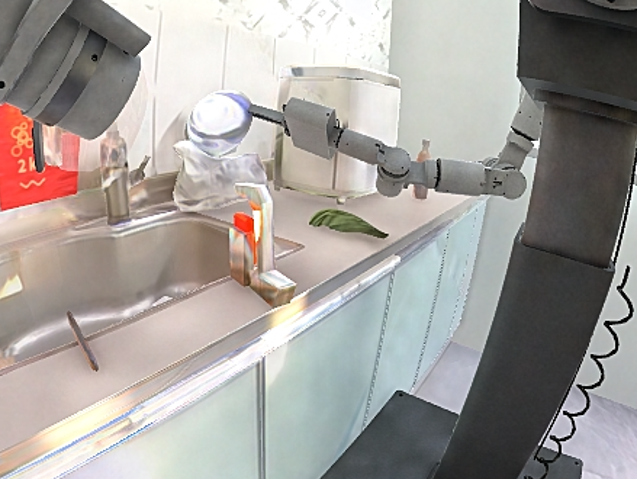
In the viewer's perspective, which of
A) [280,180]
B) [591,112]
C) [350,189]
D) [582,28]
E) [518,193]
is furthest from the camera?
[280,180]

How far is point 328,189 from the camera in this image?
914 millimetres

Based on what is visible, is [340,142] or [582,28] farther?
[340,142]

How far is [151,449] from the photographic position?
34.1 centimetres

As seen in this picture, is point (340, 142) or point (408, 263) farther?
point (408, 263)

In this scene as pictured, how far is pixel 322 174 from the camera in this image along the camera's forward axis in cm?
91.3

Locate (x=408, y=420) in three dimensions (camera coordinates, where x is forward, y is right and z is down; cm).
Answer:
(90.6, 23.4, 45.8)

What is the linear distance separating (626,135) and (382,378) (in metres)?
0.766

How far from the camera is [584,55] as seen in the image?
0.279 meters

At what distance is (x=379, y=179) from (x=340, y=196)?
0.148m

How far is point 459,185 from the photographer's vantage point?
2.444ft

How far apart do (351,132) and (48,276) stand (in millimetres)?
641

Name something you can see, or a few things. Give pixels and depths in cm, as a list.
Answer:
- mint cabinet doors (453,280): 131.5 cm
- steel sink (119,270): 69.7 cm
- white plastic bag (215,179): 78.8 cm

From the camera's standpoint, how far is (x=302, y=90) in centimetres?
88.9

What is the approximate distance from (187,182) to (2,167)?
0.380 meters

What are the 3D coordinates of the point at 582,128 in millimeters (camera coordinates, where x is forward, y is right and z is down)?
(366, 303, -130)

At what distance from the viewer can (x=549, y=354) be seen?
43.6cm

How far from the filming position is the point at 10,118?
0.506 meters
